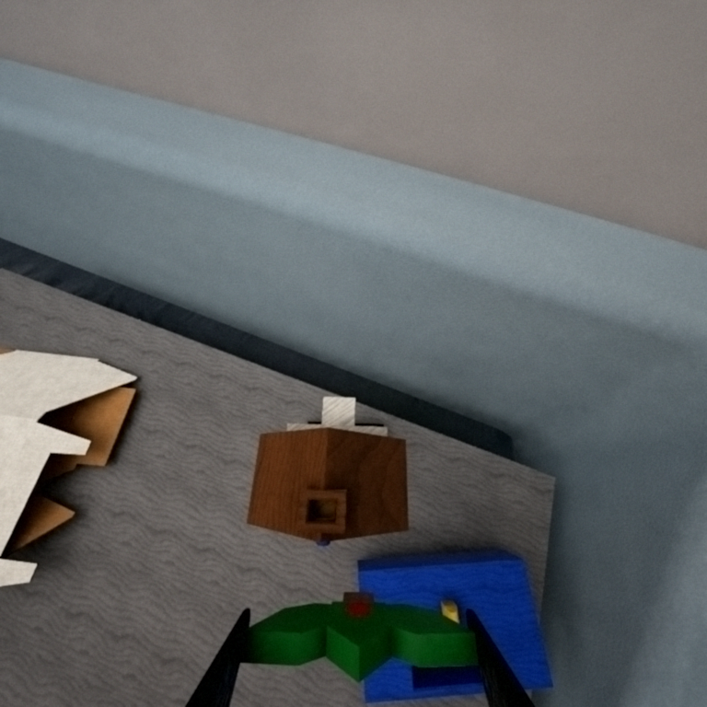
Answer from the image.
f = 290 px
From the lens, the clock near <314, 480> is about 14.8 cm away.
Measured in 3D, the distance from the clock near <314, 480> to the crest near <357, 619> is 6.1 cm.
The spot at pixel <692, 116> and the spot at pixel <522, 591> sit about 51.4 cm from each other.
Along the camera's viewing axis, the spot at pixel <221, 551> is 37.4 cm out.
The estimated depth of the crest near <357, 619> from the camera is 9.6 cm.
